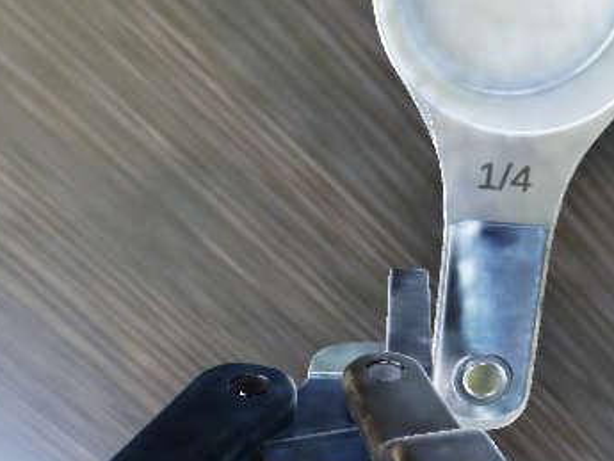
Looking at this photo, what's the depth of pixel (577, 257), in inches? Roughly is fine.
Approx. 8 in
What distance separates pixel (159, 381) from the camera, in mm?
Approx. 232 mm
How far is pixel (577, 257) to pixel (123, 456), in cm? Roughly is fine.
Approx. 14 cm
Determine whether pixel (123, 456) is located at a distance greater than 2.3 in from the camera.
Yes
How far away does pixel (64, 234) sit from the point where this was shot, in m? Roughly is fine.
Approx. 0.22 m
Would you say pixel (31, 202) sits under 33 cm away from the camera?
Yes
